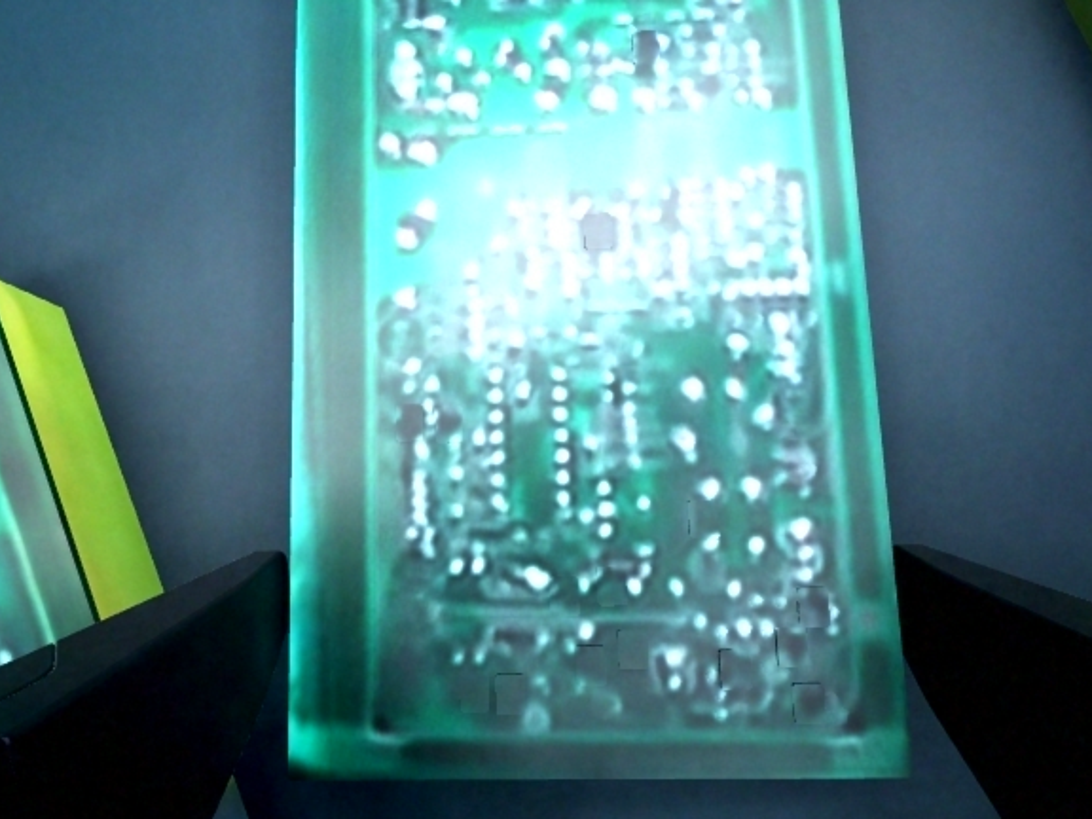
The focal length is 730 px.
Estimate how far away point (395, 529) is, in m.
0.103
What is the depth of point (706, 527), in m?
0.100
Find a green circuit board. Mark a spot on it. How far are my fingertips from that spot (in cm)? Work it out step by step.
Where the fingertips would meet: pixel (580, 583), depth ≈ 10.6 cm
Green circuit board: pixel (567, 389), depth ≈ 10.4 cm
Forward = object depth − fingertip depth = 10.4 − 10.6 = -0.2 cm
Right of the fingertips ≈ -0.2 cm
Down from the fingertips ≈ -2.8 cm
Distance = √(forward² + right² + down²) = √((-0.2)² + (-0.2)² + (-2.8)²) = 2.8 cm
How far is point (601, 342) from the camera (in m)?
0.105
